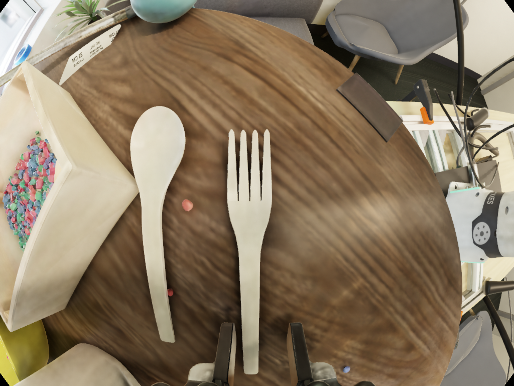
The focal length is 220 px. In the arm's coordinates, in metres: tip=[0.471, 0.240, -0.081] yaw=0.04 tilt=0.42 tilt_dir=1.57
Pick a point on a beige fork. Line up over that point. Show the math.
Beige fork: pixel (249, 223)
Going straight down, the gripper lands at: (261, 326)
Gap right in the image ≈ -0.006 m
Gap up in the image ≈ 0.063 m
Image right, in the arm's axes = (cos(yaw), sin(yaw)) = (cos(0.04), sin(0.04)) = (0.999, 0.040)
Image up, in the arm's axes = (-sin(yaw), cos(yaw)) = (-0.040, 0.999)
Move = gap right · image right + gap up · image up = -0.006 · (0.999, 0.040) + 0.063 · (-0.040, 0.999) = (-0.009, 0.063) m
Goal = tip + move = (0.471, 0.240) + (-0.009, 0.063) = (0.462, 0.303) m
Distance to move = √((-0.009)² + 0.063²) = 0.064 m
Lined up already (within 0.02 m)? 0.064 ≥ 0.02, so no
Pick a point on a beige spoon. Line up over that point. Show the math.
Beige spoon: pixel (157, 171)
Going straight down, the gripper lands at: (261, 326)
Gap right in the image ≈ -0.061 m
Gap up in the image ≈ 0.094 m
Image right, in the arm's axes = (cos(yaw), sin(yaw)) = (cos(0.04), sin(0.04)) = (0.999, 0.040)
Image up, in the arm's axes = (-sin(yaw), cos(yaw)) = (-0.040, 0.999)
Move = gap right · image right + gap up · image up = -0.061 · (0.999, 0.040) + 0.094 · (-0.040, 0.999) = (-0.065, 0.091) m
Goal = tip + move = (0.471, 0.240) + (-0.065, 0.091) = (0.406, 0.331) m
Distance to move = √((-0.065)² + 0.091²) = 0.112 m
Lined up already (within 0.02 m)? 0.112 ≥ 0.02, so no
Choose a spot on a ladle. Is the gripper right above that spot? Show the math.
Ladle: pixel (107, 22)
Going straight down, the gripper lands at: (261, 326)
Gap right in the image ≈ -0.145 m
Gap up in the image ≈ 0.243 m
Image right, in the arm's axes = (cos(yaw), sin(yaw)) = (cos(0.04), sin(0.04)) = (0.999, 0.040)
Image up, in the arm's axes = (-sin(yaw), cos(yaw)) = (-0.040, 0.999)
Move = gap right · image right + gap up · image up = -0.145 · (0.999, 0.040) + 0.243 · (-0.040, 0.999) = (-0.155, 0.237) m
Goal = tip + move = (0.471, 0.240) + (-0.155, 0.237) = (0.316, 0.477) m
Distance to move = √((-0.155)² + 0.237²) = 0.283 m
Lined up (within 0.02 m)? 0.283 ≥ 0.02, so no
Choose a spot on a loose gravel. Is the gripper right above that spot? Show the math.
Loose gravel: pixel (13, 188)
Going straight down, the gripper lands at: (261, 326)
Gap right in the image ≈ -0.222 m
Gap up in the image ≈ 0.084 m
Image right, in the arm's axes = (cos(yaw), sin(yaw)) = (cos(0.04), sin(0.04)) = (0.999, 0.040)
Image up, in the arm's axes = (-sin(yaw), cos(yaw)) = (-0.040, 0.999)
Move = gap right · image right + gap up · image up = -0.222 · (0.999, 0.040) + 0.084 · (-0.040, 0.999) = (-0.225, 0.075) m
Goal = tip + move = (0.471, 0.240) + (-0.225, 0.075) = (0.246, 0.315) m
Distance to move = √((-0.225)² + 0.075²) = 0.237 m
Lined up (within 0.02 m)? 0.237 ≥ 0.02, so no
